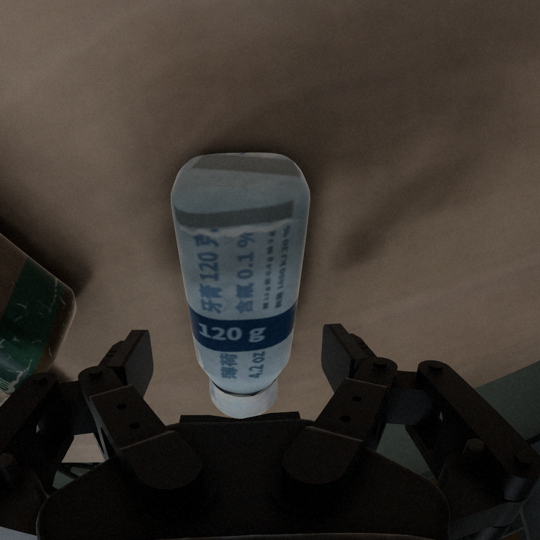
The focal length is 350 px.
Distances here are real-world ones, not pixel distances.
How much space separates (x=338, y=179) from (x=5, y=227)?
6.61 inches

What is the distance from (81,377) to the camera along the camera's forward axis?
94 mm

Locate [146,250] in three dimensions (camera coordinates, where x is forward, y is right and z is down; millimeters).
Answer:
(162, -60, -10)

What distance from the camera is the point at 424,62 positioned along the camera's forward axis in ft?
0.38

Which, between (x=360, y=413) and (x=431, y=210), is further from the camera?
(x=431, y=210)

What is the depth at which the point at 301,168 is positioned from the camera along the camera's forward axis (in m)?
0.14

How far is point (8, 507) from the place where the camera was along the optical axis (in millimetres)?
47

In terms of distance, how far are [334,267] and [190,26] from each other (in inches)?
5.12

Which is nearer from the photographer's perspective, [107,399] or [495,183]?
[107,399]

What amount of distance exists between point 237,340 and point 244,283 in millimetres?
32

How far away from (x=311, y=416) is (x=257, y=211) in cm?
22.4

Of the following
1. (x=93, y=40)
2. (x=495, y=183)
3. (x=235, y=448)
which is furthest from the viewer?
(x=495, y=183)

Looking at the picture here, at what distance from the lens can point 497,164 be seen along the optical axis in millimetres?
146

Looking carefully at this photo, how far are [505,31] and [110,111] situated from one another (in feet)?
0.57

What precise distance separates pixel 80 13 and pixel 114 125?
0.164 feet

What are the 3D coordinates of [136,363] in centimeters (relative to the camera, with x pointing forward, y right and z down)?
(11.9, -4.9, 3.4)

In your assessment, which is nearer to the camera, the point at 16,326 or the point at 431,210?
the point at 16,326

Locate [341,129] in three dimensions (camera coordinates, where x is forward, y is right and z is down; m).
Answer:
(0.134, 0.030, -0.058)

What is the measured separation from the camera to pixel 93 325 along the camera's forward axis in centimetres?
19.1

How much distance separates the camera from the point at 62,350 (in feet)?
0.67

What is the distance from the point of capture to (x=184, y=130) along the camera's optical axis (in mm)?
129

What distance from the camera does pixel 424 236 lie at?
0.17 m

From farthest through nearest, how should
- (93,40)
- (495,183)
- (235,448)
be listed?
(495,183) → (93,40) → (235,448)
